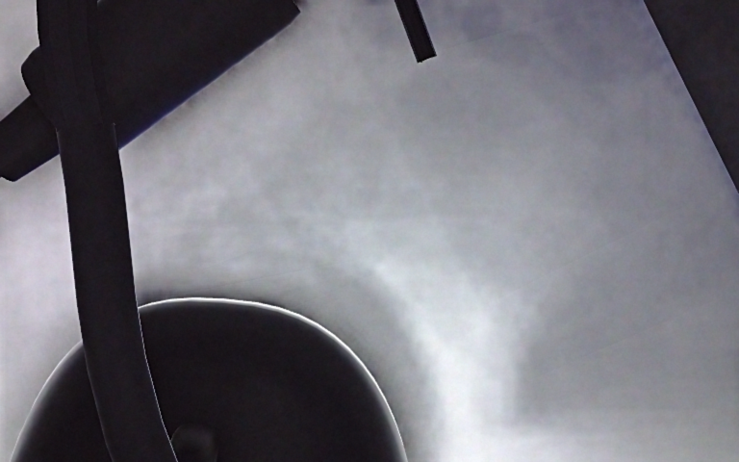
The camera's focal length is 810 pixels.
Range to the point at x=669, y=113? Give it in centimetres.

Close to 11.4 cm.

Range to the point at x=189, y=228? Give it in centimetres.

Close to 11.9 cm.

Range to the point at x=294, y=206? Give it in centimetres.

Close to 11.8 cm.

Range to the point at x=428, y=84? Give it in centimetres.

Close to 11.4 cm.

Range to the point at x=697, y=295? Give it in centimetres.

Close to 11.9 cm.

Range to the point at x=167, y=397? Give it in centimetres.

Close to 10.3 cm.

